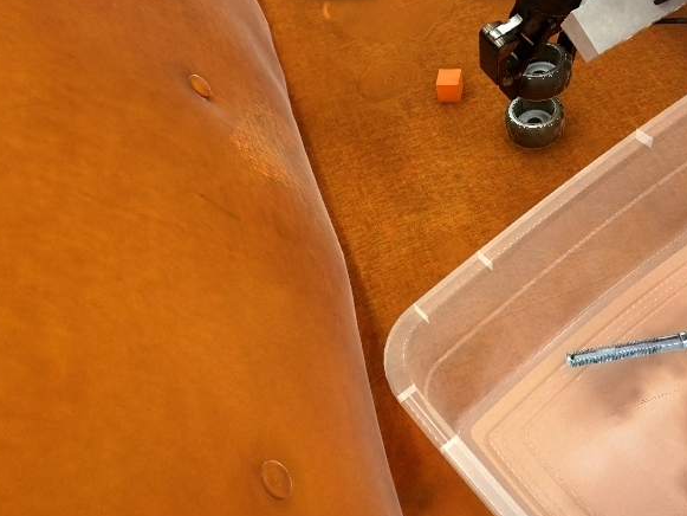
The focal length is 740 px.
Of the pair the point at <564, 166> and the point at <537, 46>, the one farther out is the point at <564, 166>.
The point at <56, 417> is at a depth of 13 inches.
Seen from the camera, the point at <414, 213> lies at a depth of 30 inches.
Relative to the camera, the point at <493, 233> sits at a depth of 29 inches.
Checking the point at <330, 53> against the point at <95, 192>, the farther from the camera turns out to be the point at <330, 53>.
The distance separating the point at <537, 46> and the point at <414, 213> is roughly 8 inches.
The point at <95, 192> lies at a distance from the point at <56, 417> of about 6 inches.
